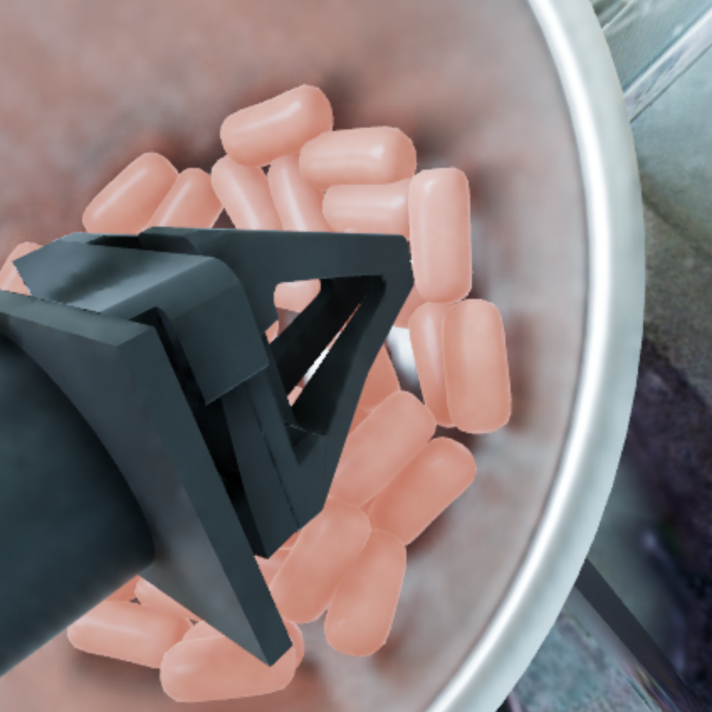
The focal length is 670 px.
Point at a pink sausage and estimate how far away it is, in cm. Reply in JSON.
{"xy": [447, 240], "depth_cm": 19.9}
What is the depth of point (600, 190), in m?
0.114
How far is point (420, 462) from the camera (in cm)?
20.1
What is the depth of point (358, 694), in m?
0.172
